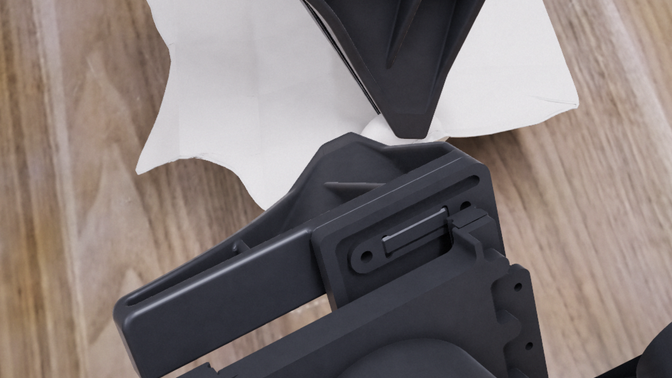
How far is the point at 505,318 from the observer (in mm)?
295

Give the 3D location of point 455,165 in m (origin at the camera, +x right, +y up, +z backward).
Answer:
(0.031, 0.006, -0.293)

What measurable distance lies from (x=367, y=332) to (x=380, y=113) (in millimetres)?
169

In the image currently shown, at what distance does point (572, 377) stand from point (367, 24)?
17.8cm

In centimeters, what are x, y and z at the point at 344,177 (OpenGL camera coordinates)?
(0.3, 0.3, -34.1)

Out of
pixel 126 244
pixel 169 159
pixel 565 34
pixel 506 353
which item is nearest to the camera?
pixel 506 353

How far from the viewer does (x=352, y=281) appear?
290 millimetres

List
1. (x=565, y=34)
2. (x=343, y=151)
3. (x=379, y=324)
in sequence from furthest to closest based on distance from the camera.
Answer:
(x=565, y=34) → (x=343, y=151) → (x=379, y=324)

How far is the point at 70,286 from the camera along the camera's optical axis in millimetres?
515

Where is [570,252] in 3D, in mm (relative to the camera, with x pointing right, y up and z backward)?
(104, -28, -505)

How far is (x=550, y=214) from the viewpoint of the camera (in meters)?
0.516

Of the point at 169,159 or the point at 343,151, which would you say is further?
the point at 169,159

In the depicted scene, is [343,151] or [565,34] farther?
[565,34]

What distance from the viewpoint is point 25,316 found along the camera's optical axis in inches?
20.03

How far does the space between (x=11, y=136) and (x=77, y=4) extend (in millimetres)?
87

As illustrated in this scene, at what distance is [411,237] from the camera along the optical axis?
291 millimetres

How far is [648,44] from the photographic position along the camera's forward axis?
1.853 feet

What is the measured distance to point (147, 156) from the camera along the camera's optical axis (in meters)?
0.485

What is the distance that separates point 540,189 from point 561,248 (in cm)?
3.2

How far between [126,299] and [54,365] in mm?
236

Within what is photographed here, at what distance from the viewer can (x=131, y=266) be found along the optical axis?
0.519 metres

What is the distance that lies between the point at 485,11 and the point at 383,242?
0.230m

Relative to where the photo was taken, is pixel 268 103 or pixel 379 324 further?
pixel 268 103
